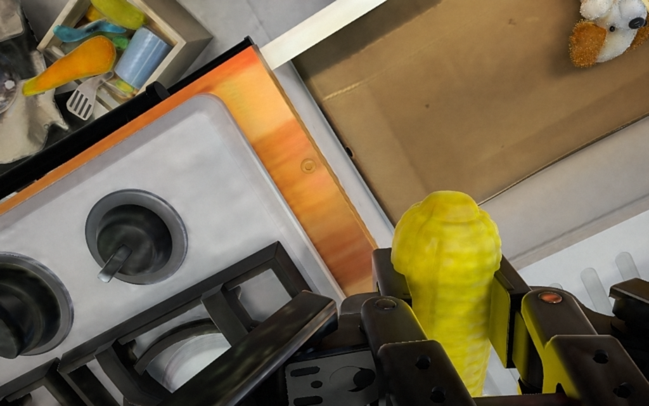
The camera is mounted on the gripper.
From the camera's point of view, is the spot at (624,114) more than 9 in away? Yep
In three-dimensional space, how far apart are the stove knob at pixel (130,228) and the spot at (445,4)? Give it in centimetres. About 21.4 cm
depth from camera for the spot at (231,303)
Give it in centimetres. About 24.1 cm
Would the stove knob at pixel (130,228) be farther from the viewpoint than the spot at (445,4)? Nope
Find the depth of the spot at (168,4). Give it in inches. About 27.7 in
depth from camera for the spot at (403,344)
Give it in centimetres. About 9.7 cm
